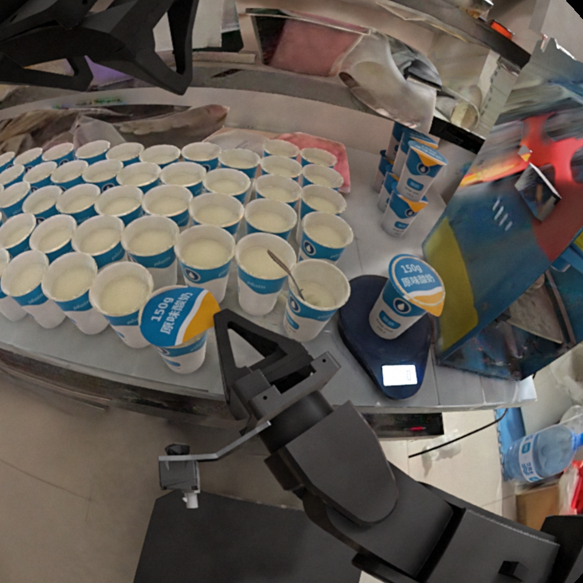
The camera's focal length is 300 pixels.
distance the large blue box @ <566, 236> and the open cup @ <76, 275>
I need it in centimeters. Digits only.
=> 52.7
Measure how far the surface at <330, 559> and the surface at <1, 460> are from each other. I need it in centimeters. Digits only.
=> 124.0
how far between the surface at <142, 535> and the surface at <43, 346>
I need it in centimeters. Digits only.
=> 85.5
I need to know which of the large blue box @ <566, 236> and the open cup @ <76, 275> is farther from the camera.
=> open cup
